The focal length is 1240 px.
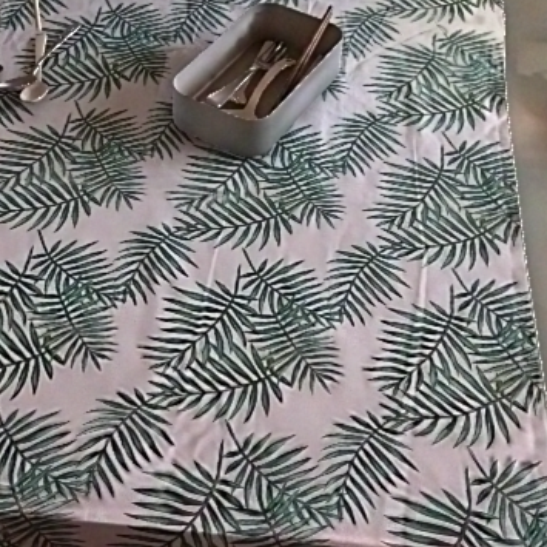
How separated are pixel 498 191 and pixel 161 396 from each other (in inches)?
18.04

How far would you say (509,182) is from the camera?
1.381 meters

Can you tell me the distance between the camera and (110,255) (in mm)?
1275

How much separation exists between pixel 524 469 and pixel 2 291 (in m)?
0.524

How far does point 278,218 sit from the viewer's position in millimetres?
1324

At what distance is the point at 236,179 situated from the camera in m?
1.363

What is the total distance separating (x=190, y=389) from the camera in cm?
116.1

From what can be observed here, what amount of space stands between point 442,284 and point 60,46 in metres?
0.577

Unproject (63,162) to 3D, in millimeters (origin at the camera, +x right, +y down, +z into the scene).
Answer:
(-233, -123, 1368)

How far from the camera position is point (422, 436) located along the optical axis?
1139 mm

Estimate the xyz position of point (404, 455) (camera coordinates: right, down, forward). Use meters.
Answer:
(0.115, 0.160, 1.124)

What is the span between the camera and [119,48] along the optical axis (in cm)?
151.9

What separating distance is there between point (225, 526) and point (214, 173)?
1.454ft

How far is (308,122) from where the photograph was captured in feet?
4.714

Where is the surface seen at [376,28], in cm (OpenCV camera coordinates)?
(13.2, -31.2, 157.2)

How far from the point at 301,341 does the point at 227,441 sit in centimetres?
13.8

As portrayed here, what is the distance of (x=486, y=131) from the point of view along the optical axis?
4.724ft
